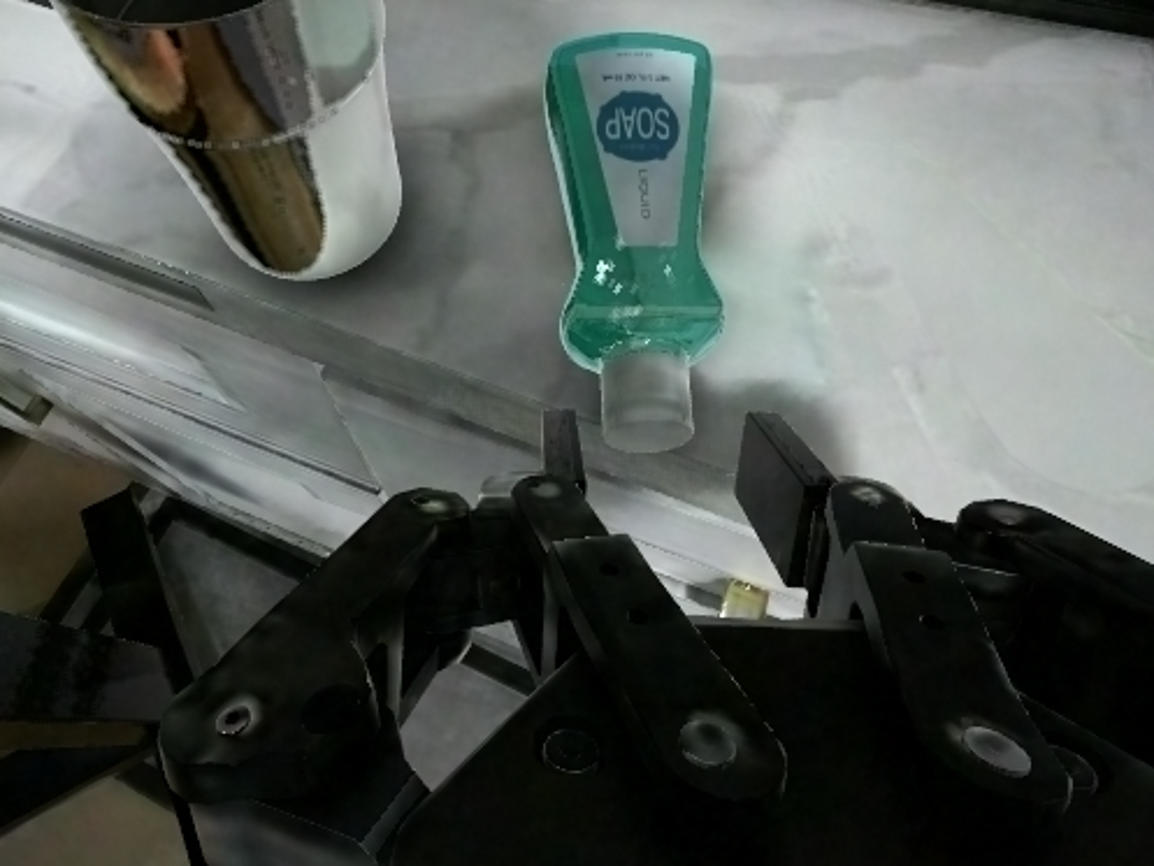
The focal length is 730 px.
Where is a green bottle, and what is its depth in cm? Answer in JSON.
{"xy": [625, 89], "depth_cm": 21.0}
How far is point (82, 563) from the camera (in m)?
1.145
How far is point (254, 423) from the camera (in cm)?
42.8
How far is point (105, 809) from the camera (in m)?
1.021
